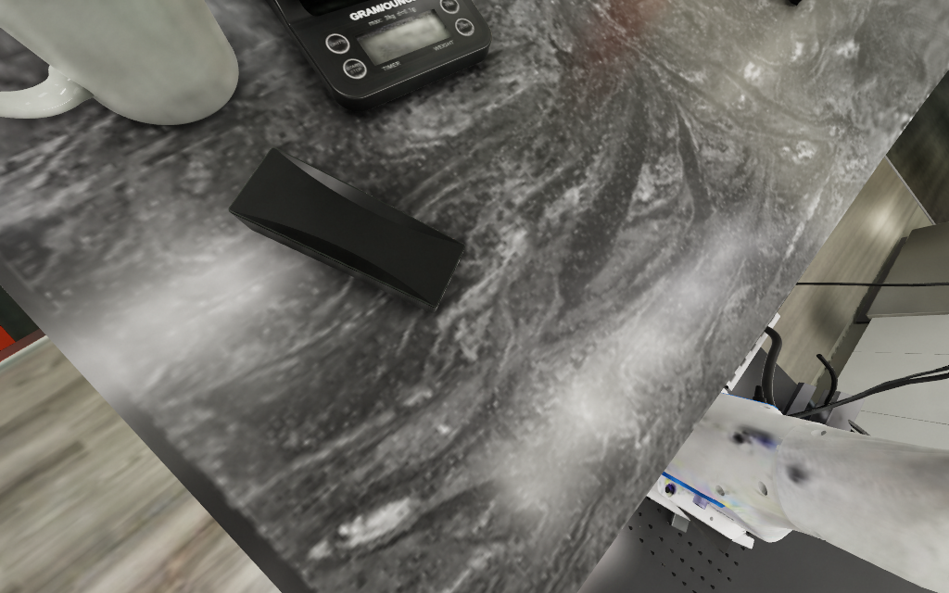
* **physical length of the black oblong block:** 0.119 metres.
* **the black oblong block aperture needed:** 0.047 metres.
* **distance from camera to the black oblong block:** 0.165 metres.
